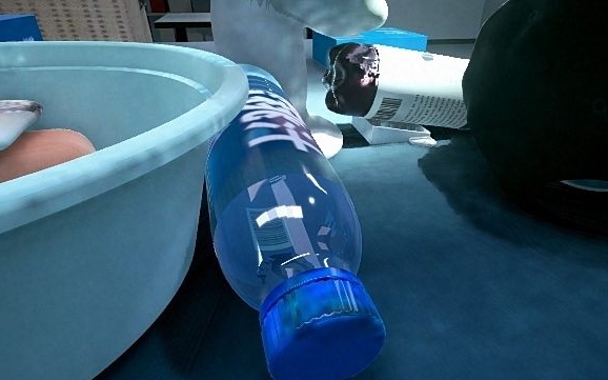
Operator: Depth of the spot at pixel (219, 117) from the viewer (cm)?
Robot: 11.8 centimetres.
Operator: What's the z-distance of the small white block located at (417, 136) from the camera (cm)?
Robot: 35.0 centimetres.
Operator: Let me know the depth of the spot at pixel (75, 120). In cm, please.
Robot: 26.1 centimetres.
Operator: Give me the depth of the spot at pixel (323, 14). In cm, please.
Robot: 27.6 centimetres.
